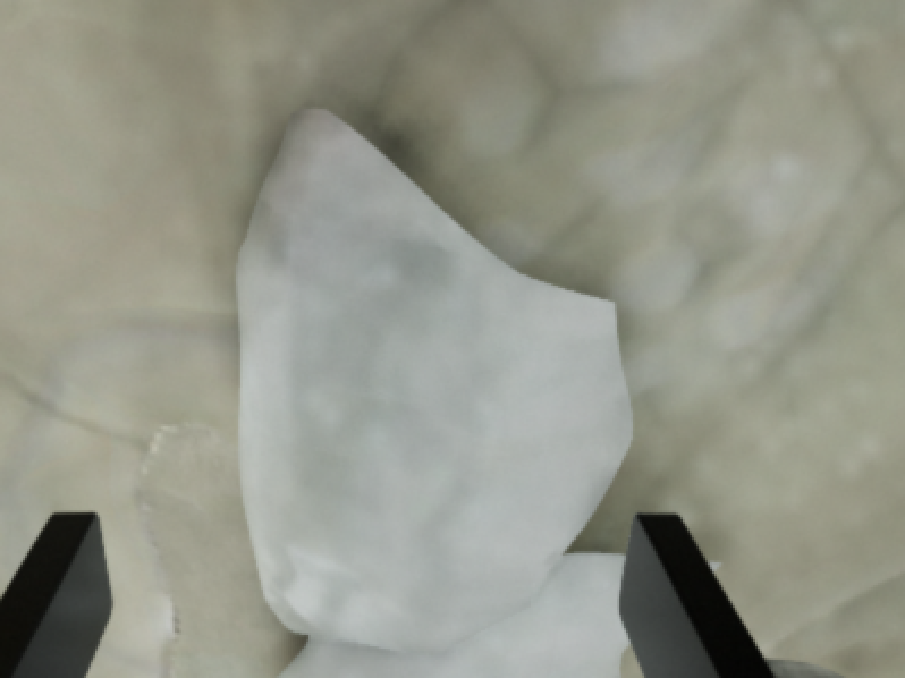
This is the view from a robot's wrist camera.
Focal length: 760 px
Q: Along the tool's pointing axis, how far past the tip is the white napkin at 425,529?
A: 0.3 inches
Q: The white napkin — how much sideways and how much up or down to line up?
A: 0.5 inches to the right, then 0.5 inches down
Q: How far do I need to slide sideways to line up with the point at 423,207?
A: 0.4 inches to the right
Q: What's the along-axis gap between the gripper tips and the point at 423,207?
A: 0.4 inches
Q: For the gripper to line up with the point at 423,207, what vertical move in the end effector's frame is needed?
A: 2.1 inches up
